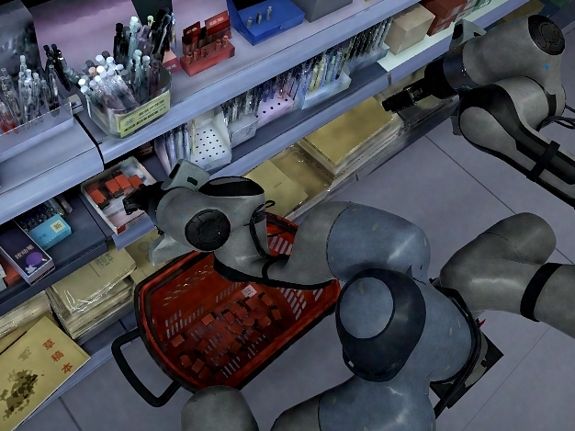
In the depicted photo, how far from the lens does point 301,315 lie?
5.227 feet

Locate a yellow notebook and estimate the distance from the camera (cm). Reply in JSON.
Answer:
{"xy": [35, 361], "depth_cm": 134.0}

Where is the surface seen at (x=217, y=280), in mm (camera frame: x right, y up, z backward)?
(-192, -176, -1551)

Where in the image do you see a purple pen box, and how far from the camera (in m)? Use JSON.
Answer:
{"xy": [10, 234], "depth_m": 1.023}

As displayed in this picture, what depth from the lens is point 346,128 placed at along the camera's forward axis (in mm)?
1791

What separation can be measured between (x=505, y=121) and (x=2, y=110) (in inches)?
28.56

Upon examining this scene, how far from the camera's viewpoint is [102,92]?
811 mm

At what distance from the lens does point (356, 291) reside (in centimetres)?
64.0

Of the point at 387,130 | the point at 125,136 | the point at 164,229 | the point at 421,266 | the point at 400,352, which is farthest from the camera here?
the point at 387,130

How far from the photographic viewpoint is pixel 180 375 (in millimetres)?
1233

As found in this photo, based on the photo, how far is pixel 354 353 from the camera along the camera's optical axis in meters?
0.64

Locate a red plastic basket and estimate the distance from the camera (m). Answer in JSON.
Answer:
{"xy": [172, 364], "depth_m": 1.241}

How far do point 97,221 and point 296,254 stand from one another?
51.2 centimetres

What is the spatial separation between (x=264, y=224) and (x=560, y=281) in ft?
1.60

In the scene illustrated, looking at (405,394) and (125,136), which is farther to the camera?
(125,136)

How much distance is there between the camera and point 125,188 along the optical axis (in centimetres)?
119.1

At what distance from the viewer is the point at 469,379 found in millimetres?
1298

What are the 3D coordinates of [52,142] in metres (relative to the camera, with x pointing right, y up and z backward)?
(-0.372, 0.115, -0.872)

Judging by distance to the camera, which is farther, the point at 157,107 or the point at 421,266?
the point at 157,107

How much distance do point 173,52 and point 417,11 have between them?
2.899ft
